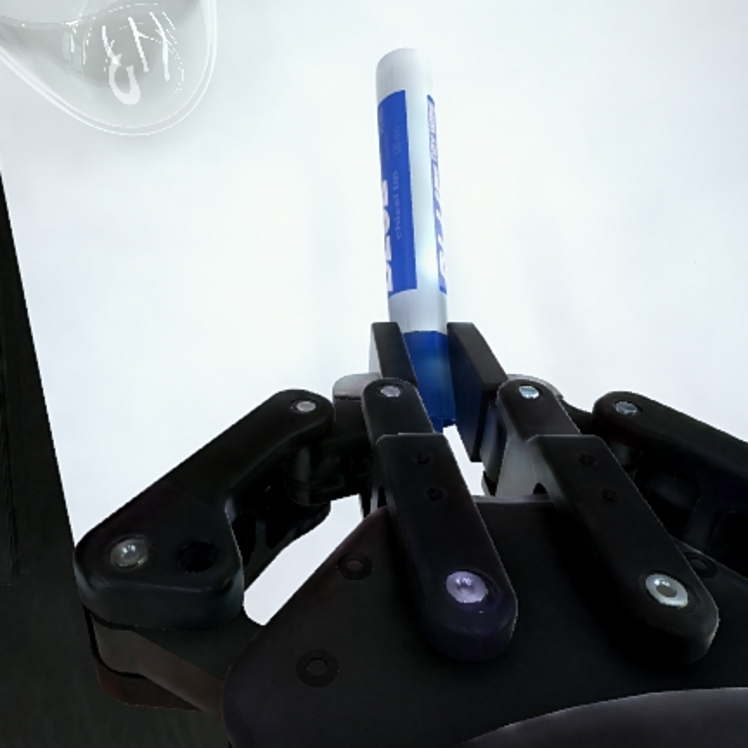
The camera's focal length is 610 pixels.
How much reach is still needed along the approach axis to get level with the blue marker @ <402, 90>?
4.5 centimetres
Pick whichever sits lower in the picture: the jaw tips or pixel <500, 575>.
pixel <500, 575>
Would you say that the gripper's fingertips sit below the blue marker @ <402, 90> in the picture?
yes
